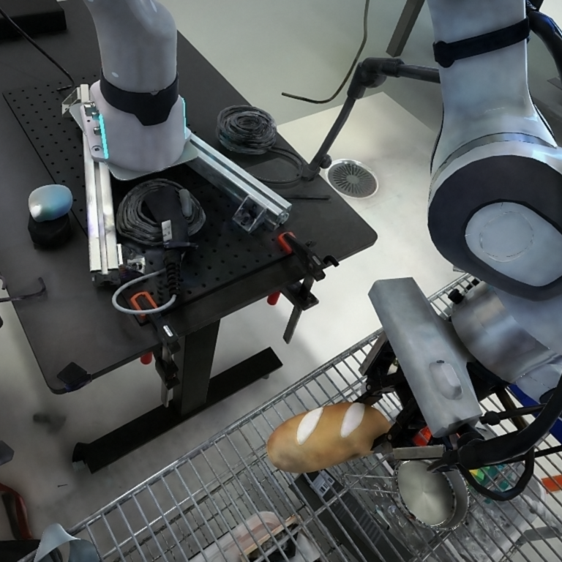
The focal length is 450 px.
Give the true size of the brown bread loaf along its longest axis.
5.4 inches
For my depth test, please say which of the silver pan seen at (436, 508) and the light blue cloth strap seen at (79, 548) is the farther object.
the silver pan
